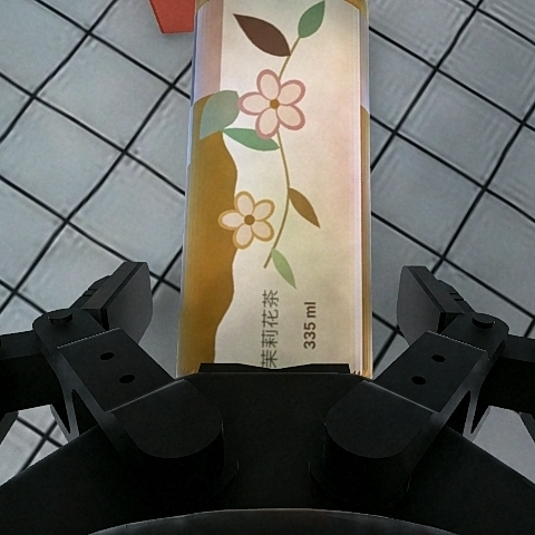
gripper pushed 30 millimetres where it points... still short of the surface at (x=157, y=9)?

yep

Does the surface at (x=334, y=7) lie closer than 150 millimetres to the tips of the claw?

yep

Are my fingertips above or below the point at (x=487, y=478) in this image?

above

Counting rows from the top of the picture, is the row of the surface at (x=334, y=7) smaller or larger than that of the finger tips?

smaller

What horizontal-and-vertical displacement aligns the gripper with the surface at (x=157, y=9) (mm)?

left by 49 millimetres / up by 96 millimetres

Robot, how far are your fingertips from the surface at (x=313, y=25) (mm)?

about 84 millimetres

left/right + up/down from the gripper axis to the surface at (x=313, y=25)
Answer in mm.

right by 13 millimetres / up by 83 millimetres

